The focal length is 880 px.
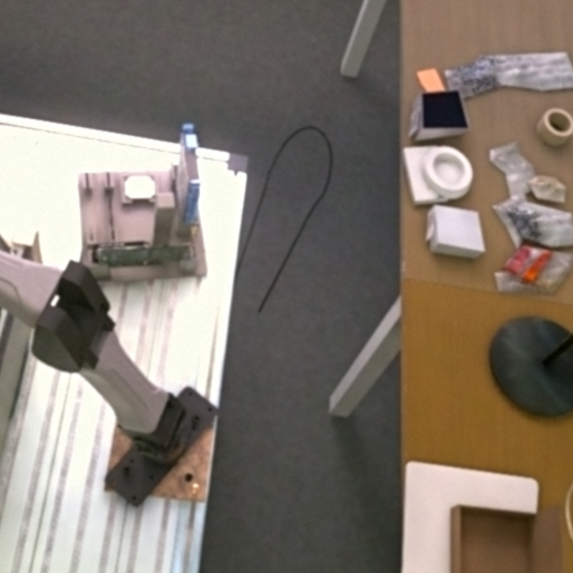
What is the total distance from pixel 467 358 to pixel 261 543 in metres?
0.832

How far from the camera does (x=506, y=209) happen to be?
1.805m

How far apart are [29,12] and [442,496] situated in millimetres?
2038

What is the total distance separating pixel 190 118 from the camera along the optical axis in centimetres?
269.0

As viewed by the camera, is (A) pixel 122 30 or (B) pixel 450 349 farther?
(A) pixel 122 30

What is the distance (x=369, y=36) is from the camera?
8.870ft

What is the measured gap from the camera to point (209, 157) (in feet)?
5.417

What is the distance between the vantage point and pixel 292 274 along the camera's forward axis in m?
2.520

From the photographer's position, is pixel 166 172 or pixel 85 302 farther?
pixel 166 172

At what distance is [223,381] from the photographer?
2.345 m

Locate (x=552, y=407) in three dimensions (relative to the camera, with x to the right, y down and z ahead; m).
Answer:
(0.491, 0.223, 1.617)

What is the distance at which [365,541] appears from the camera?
87.75 inches

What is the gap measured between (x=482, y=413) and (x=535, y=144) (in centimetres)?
64.8

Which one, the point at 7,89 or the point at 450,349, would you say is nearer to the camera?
the point at 450,349

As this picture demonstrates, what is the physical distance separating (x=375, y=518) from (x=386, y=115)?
4.226 feet

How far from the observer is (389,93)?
9.439ft

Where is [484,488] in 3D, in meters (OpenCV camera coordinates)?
(0.345, 0.352, 1.532)
